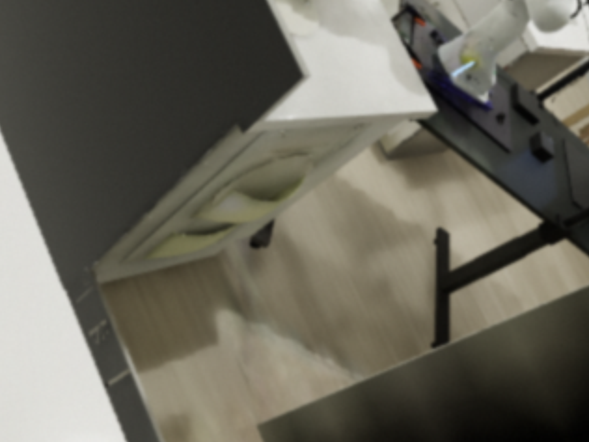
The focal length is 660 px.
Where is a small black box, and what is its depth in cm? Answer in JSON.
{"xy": [520, 99], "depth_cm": 229.2}
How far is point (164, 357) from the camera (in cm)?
200.0
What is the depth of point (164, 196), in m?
1.494
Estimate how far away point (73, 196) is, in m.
1.752
